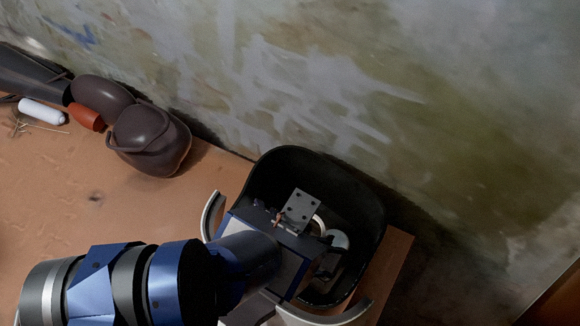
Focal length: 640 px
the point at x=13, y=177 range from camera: 83.5 centimeters.
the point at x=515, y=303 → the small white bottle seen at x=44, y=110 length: 69.1 centimeters.
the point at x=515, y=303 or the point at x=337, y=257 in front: The point at x=337, y=257.
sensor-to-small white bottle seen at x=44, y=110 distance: 86.0 centimeters.
